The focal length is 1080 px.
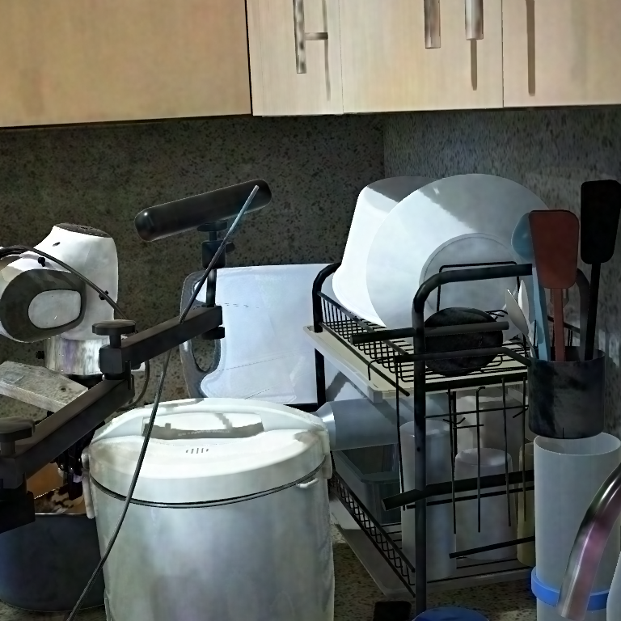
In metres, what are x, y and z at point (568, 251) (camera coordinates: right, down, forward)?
(0.262, -0.060, 1.094)

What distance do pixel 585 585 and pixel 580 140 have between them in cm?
60.9

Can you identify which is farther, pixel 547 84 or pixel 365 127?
pixel 365 127

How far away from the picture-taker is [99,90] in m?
1.562

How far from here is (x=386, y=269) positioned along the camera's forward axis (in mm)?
1244

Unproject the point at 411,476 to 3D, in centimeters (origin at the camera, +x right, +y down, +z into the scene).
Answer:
(11.7, 19.2, 124.5)

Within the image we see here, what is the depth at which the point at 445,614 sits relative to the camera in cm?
100.5

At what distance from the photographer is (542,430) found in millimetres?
1185

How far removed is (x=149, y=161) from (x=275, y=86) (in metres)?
0.474

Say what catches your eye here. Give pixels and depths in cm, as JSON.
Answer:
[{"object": "red silicone spatula", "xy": [552, 254], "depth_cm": 110.1}, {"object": "black turner", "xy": [605, 196], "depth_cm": 111.0}, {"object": "black dish rack", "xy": [579, 385], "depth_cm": 116.0}, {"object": "white lidded container", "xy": [194, 441], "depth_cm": 120.1}]

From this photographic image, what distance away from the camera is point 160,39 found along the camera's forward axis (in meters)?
1.570

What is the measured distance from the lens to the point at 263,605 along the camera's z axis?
3.664 ft

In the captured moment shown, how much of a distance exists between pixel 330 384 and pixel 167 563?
56.1 cm

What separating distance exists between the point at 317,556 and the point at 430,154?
0.768 meters

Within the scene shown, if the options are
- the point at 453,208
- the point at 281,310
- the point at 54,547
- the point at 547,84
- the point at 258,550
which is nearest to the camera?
the point at 547,84

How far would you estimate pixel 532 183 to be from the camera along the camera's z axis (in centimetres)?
135.1

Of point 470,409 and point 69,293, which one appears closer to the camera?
point 69,293

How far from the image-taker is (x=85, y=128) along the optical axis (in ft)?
5.964
